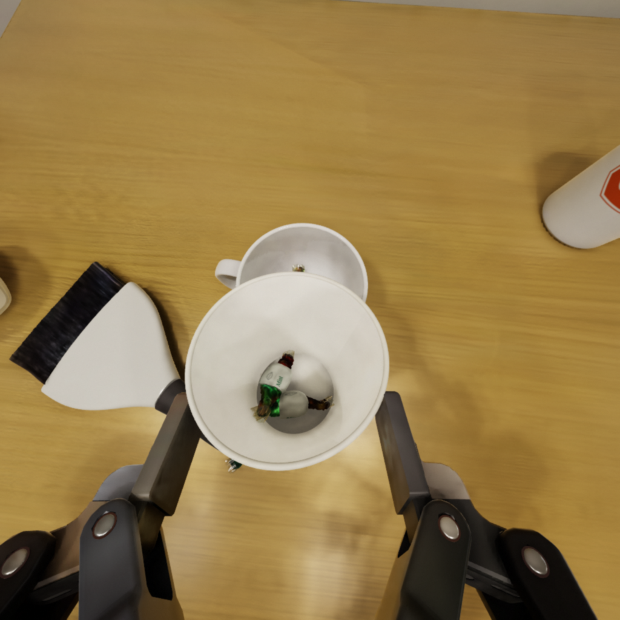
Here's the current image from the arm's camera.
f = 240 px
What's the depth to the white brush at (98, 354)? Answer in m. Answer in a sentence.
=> The white brush at (98, 354) is at a depth of 0.260 m.
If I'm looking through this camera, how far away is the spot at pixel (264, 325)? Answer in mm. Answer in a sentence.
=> The range from the camera to the spot at pixel (264, 325) is 160 mm.
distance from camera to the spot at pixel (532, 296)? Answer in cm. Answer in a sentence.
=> Relative to the camera, the spot at pixel (532, 296) sits at a depth of 30.6 cm.
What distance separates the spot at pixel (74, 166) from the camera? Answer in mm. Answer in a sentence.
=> Along the camera's viewing axis, the spot at pixel (74, 166) is 356 mm out.
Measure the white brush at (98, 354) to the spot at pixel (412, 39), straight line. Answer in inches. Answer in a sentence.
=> The spot at pixel (412, 39) lies at a distance from the white brush at (98, 354) of about 25.9 in.
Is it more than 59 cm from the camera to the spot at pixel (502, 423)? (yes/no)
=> No
